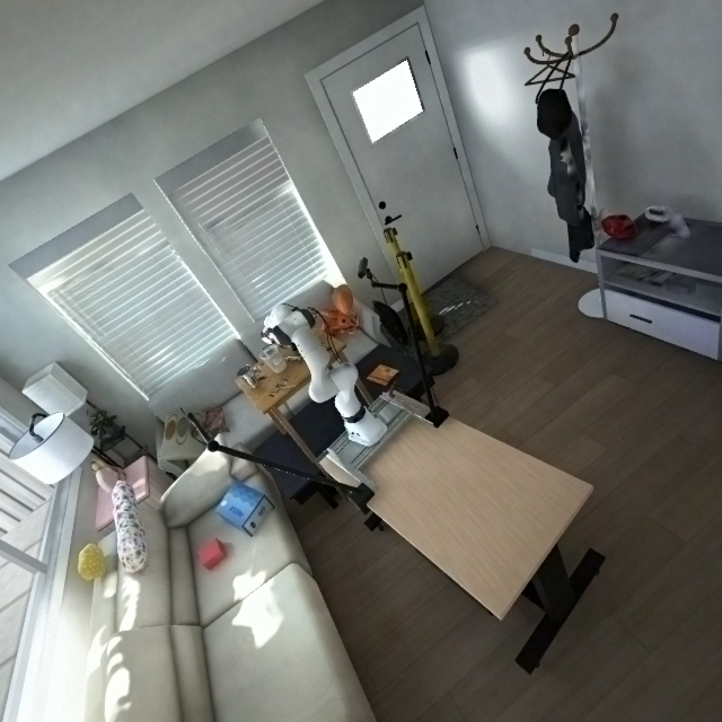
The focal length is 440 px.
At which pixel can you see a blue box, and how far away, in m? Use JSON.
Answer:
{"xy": [239, 508], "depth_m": 2.586}

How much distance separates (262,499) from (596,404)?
207.8 centimetres

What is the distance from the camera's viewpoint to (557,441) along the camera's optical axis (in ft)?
8.42

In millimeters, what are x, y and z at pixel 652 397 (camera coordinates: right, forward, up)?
(1678, 2521, -211)

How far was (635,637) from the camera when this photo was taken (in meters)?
1.77

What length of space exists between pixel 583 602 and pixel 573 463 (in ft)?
2.40

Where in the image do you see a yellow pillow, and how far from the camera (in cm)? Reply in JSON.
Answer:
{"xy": [95, 562], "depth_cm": 248.4}

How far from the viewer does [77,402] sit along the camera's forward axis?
318.8cm

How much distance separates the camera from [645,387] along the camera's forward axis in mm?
2587

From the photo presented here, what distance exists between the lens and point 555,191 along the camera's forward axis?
2746mm

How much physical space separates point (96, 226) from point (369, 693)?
3233 mm

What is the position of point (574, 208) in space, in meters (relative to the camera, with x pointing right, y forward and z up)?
(1.326, 2.717, 0.948)

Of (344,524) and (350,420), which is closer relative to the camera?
(350,420)

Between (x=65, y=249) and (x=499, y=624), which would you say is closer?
(x=499, y=624)

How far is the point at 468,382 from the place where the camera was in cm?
322.4

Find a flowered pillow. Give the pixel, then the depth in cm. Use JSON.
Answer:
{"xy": [135, 534], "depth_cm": 248.9}

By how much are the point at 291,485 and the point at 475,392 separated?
1.43 meters

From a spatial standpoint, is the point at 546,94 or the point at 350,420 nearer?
the point at 350,420

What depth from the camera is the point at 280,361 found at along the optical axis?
2576 mm

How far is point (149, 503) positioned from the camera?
3.00 m

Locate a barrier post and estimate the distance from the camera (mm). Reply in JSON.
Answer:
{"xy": [443, 361], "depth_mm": 3439}

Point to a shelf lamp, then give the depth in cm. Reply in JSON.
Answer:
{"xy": [55, 384], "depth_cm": 307.9}
